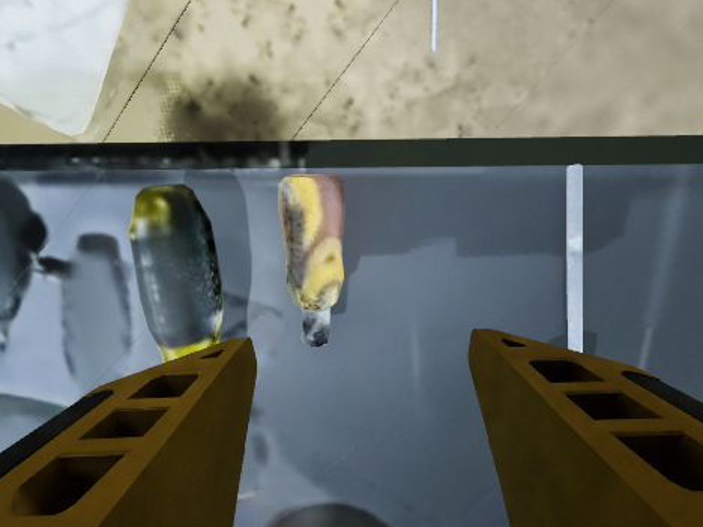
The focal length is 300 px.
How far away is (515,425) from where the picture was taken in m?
0.071

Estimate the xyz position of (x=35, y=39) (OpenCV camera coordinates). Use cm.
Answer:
(-25.8, -18.5, 22.4)

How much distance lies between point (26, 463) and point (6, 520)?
1.1cm

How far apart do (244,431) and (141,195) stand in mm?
102

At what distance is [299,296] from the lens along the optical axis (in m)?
0.139

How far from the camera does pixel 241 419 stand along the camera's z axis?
3.39 inches

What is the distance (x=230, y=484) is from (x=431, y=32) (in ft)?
1.047

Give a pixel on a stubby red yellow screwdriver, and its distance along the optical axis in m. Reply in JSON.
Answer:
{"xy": [301, 204], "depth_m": 0.120}

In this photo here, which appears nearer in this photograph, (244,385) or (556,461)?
(556,461)

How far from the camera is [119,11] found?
230 mm

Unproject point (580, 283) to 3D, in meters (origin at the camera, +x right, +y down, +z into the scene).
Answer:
(0.106, 0.007, 0.146)

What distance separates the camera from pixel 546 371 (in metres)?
0.075

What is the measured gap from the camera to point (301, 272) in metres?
0.133

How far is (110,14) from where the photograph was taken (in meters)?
0.229

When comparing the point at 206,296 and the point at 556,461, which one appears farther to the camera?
the point at 206,296

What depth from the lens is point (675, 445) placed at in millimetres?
51

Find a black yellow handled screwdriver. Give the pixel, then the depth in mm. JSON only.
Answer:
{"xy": [179, 284], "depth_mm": 133}

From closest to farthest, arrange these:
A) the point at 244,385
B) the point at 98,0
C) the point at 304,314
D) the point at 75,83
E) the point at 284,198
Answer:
the point at 244,385 < the point at 284,198 < the point at 304,314 < the point at 98,0 < the point at 75,83
